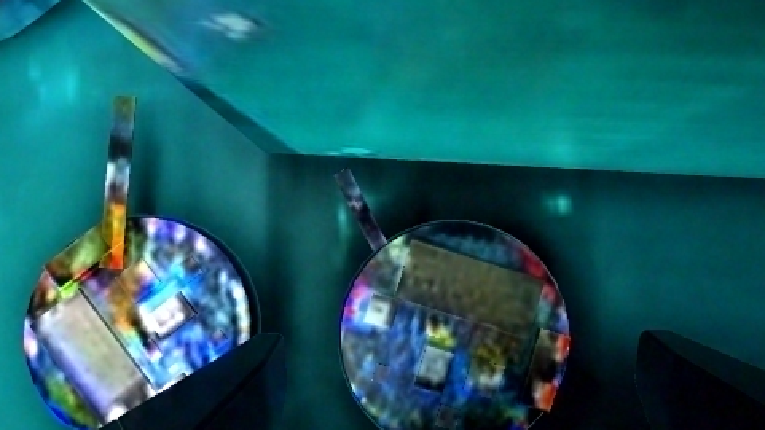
**how far to strafe and how far to raise or lower to aim at the round electronic disc at pixel x=475, y=309
Use cm.**
0.4 cm to the right; 0.1 cm up.

**How far to the left or right of where the gripper is pointing is the spot at pixel x=67, y=371? Use cm.**
7.4 cm to the left.

**What's the approach distance from the fingertips to the round electronic disc at pixel x=475, y=309? Use cm.**
About 1.8 cm.

**What's the left-right separation from the fingertips to the spot at pixel x=541, y=172? Use cm.**
2.0 cm to the right.

**Compute the distance along the gripper's forward axis from the finger tips to the spot at pixel x=541, y=172. Use cm.**
About 4.1 cm.

